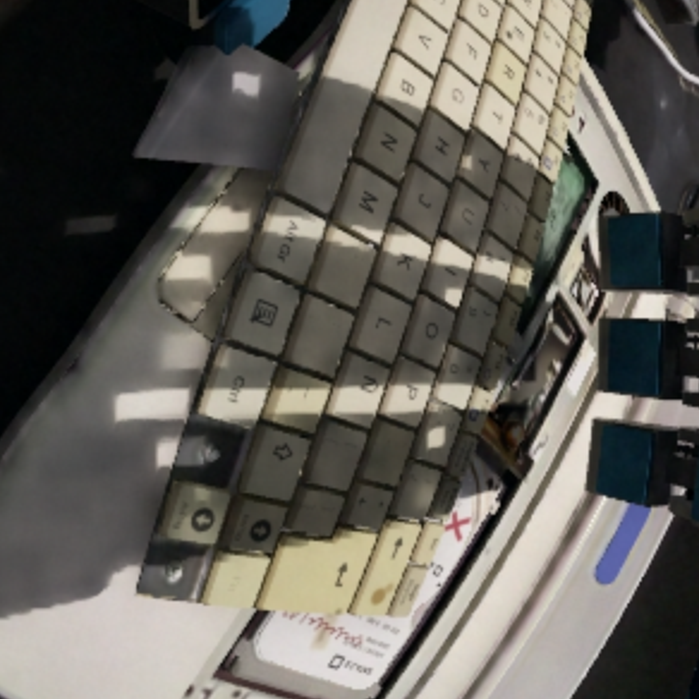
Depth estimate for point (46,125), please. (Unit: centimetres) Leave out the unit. 11.2
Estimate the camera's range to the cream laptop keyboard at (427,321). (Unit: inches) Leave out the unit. 6.0
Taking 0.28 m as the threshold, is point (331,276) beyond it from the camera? no
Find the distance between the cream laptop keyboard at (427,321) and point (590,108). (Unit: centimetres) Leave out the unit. 12.7
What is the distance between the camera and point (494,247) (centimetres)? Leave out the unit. 16.3
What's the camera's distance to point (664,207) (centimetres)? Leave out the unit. 29.2
